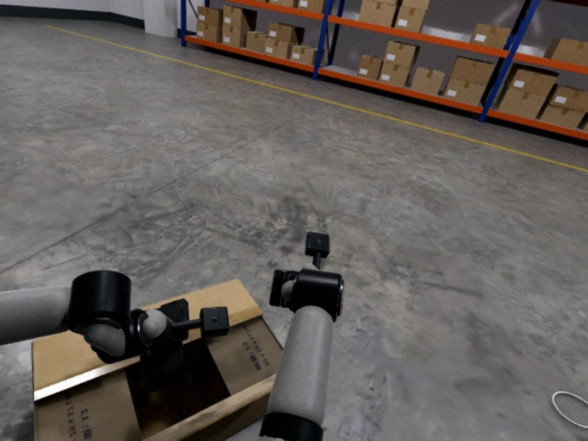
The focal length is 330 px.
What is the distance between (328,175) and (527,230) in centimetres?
113.9

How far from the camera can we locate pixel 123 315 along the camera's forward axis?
38.3 cm

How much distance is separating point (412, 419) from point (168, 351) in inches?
26.05

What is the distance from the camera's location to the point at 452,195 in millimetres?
2067

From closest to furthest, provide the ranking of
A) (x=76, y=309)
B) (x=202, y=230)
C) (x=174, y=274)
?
(x=76, y=309) < (x=174, y=274) < (x=202, y=230)

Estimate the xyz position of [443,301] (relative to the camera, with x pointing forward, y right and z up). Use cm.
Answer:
(122.9, 54.9, -29.9)

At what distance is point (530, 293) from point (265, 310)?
3.593ft

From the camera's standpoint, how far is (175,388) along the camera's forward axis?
0.80 m

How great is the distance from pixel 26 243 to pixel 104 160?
69.9 centimetres

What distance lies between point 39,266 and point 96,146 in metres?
0.98

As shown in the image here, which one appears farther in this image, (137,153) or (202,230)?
(137,153)

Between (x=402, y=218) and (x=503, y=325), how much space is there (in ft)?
2.24

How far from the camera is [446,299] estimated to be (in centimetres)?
124.5

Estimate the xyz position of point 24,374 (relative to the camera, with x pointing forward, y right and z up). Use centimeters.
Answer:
(77.8, -62.8, -35.8)

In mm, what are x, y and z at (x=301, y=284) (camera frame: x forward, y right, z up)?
(421, 10, -80)

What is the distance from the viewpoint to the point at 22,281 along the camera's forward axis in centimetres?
99.6

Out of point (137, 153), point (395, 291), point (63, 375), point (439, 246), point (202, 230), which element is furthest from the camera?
point (137, 153)

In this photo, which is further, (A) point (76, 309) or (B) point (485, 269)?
(B) point (485, 269)

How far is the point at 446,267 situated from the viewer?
1412 millimetres

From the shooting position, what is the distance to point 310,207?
1652mm

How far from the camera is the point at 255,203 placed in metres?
1.60

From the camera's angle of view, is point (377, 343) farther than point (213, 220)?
No

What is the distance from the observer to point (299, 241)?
139.9cm
